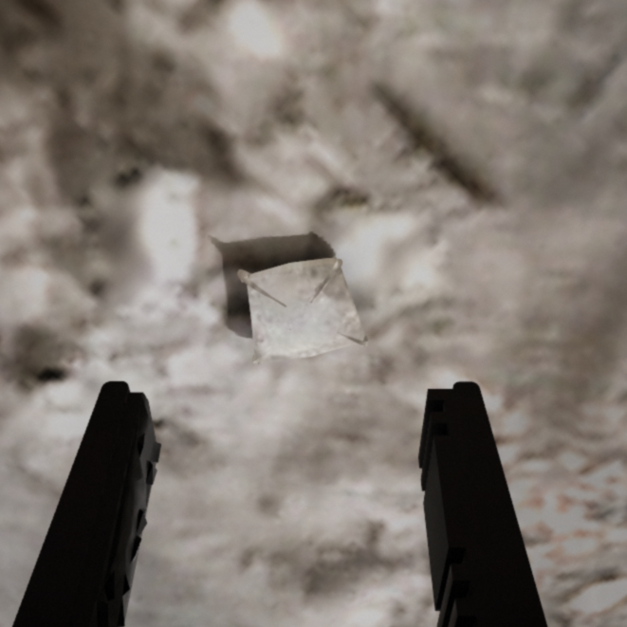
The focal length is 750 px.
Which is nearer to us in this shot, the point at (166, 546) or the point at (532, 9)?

the point at (532, 9)

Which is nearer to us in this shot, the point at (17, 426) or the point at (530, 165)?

the point at (530, 165)

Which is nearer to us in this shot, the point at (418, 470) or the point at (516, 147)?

the point at (516, 147)

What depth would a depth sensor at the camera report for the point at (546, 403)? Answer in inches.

6.0 inches

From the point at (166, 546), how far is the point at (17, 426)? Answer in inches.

1.6 inches

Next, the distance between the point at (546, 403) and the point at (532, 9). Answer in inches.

3.0 inches

